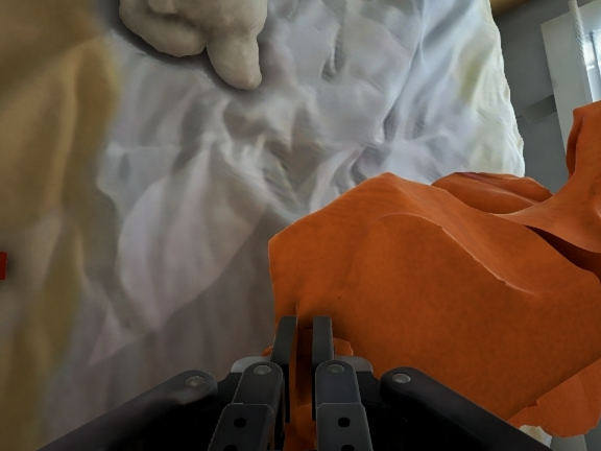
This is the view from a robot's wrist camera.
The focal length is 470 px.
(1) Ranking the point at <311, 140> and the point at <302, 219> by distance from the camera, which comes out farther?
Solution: point at <311, 140>
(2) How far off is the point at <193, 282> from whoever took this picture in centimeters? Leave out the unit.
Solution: 34.3
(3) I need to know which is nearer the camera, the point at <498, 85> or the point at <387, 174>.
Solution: point at <387, 174>
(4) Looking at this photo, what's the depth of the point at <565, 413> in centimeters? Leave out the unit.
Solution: 40.8
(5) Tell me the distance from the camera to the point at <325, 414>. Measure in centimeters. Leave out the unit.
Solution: 11.0
